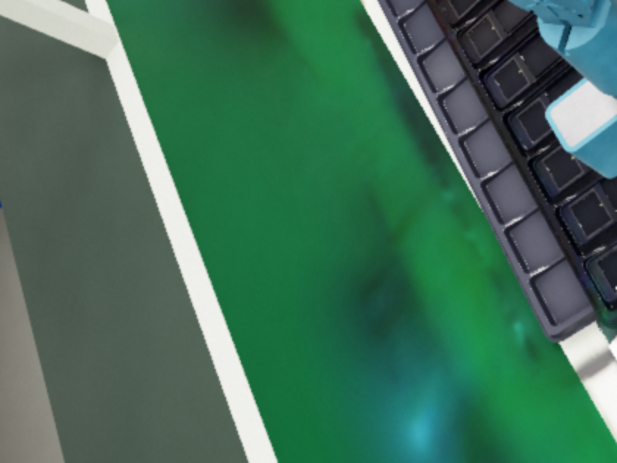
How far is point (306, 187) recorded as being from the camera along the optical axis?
1.059m

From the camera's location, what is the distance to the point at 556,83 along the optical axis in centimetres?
78.1

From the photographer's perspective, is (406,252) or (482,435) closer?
(482,435)

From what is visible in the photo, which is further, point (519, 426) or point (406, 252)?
point (406, 252)

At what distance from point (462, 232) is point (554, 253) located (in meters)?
0.133

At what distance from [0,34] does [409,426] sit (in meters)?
1.312

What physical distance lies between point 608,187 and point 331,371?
0.426 metres

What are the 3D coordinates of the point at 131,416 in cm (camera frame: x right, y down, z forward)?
(-26.7, 28.9, 122.5)

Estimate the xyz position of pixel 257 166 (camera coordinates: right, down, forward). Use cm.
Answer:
(-6.7, -9.1, 113.4)

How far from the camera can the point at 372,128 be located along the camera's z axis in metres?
0.996

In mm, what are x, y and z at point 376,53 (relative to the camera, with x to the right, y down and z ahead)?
(94, -231, 1016)

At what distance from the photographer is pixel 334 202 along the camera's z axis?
101.8cm

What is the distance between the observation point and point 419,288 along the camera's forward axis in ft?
2.940

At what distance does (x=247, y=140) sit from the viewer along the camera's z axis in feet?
3.807

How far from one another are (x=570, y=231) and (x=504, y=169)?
0.121m

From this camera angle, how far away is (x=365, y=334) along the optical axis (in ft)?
3.084

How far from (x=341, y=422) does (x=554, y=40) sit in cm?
60.1

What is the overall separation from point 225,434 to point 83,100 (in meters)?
0.716

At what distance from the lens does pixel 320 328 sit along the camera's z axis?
992mm

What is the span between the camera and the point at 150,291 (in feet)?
4.101
